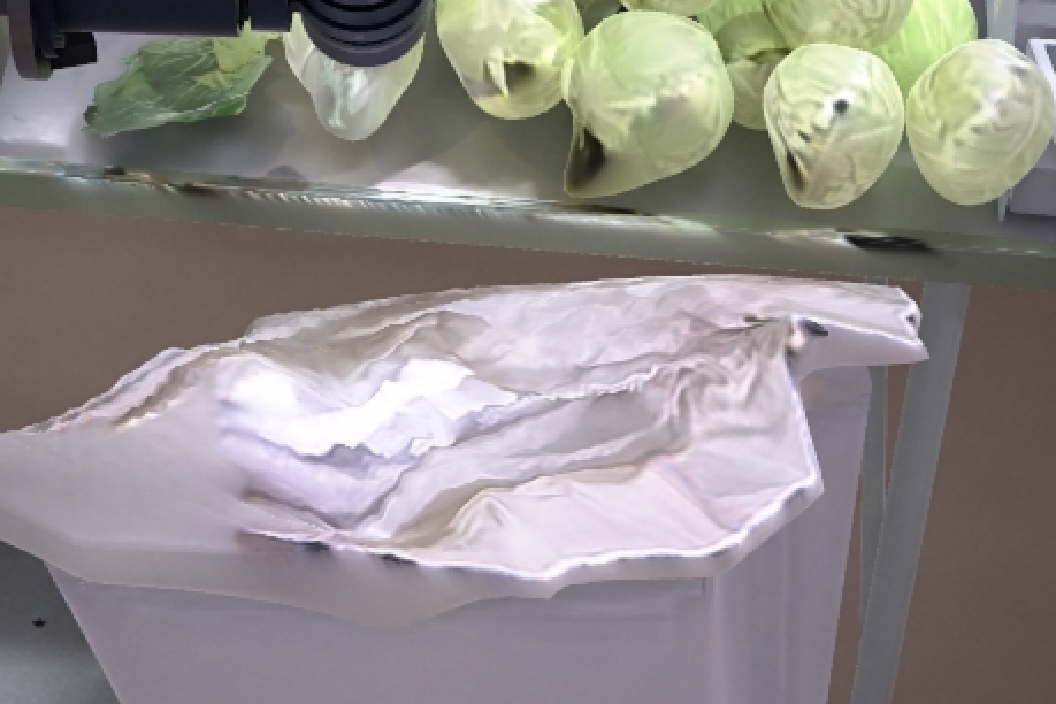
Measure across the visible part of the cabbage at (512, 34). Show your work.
True size ≈ 11.2 cm
Edge pixels: (446, 52), (579, 18)
Apparent size = √((579 - 446)² + (52 - 18)²) = 137 px
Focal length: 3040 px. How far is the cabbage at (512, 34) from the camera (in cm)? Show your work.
Distance from the camera = focal length × true size / apparent size = 3040 × 11.2 / 137 = 248.5 cm
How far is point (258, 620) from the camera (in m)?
2.226
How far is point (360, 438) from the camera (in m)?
2.317
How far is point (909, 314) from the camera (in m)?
2.397
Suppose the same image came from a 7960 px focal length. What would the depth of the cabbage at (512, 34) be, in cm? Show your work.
Distance from the camera = focal length × true size / apparent size = 7960 × 11.2 / 137 = 650.7 cm
